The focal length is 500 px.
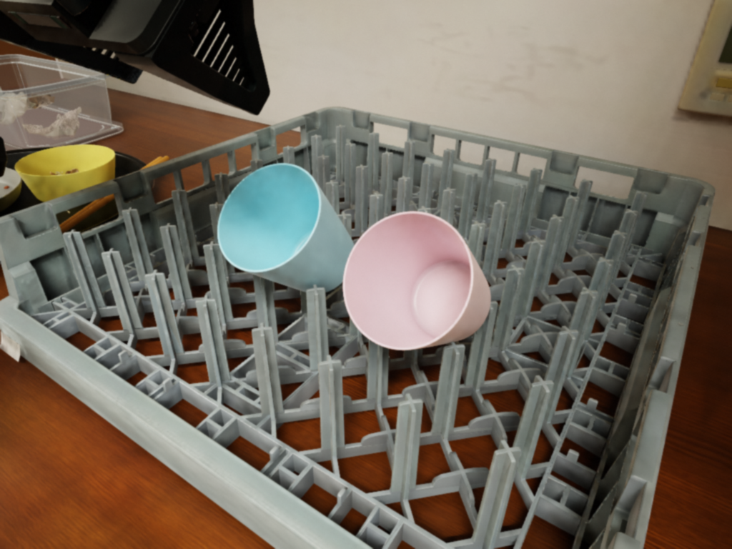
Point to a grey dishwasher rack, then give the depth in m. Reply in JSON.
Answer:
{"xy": [337, 139], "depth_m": 0.674}

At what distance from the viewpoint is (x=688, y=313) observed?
0.319m

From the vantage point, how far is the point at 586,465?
0.343 meters

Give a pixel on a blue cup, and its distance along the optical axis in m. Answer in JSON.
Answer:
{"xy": [294, 227], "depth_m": 0.390}

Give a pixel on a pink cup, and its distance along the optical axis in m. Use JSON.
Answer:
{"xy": [392, 282], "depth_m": 0.330}

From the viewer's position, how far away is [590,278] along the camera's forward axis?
49.3 centimetres

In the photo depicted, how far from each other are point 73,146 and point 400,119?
18.39 inches

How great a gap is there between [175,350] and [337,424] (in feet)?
0.526

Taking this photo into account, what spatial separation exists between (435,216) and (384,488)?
7.12 inches

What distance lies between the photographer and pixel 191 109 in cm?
107.0

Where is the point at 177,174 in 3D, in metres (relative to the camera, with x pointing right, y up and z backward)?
(-0.202, 0.108, -0.536)

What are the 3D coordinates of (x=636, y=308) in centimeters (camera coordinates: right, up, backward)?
(25.4, -3.2, -46.9)

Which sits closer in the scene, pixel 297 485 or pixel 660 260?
pixel 297 485

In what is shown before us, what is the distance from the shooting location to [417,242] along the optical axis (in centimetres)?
31.6

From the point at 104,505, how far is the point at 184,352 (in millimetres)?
122

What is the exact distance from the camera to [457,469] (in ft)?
1.013

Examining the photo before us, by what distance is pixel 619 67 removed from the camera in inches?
24.70

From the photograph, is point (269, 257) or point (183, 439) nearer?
point (183, 439)

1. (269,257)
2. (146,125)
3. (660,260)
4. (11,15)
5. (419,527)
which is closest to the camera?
(11,15)

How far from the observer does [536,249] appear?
0.411m
